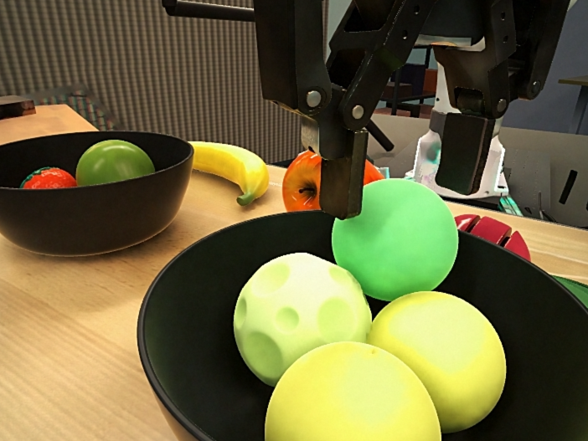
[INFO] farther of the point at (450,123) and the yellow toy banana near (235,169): yellow toy banana near (235,169)
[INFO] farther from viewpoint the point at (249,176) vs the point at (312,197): point at (249,176)
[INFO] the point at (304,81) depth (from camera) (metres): 0.136
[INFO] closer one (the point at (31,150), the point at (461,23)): point at (461,23)
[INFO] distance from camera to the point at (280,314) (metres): 0.174
